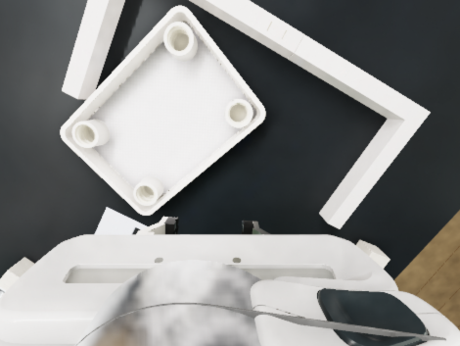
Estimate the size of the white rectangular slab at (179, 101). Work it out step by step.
Actual size ≈ 21.0 cm
Opposite edges: (103, 179), (225, 56)
Size in pixels = √((225 − 103)² + (179 − 56)²) = 173 px
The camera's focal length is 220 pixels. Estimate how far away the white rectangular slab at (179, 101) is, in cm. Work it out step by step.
Distance = focal length × actual size ÷ size in pixels = 220 × 21.0 ÷ 173 = 26.7 cm
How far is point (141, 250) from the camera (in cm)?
13.8
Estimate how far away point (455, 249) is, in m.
1.168
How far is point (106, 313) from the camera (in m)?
0.069
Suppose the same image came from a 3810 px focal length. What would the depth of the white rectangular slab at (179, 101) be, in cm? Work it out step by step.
Distance = focal length × actual size ÷ size in pixels = 3810 × 21.0 ÷ 173 = 462.5 cm
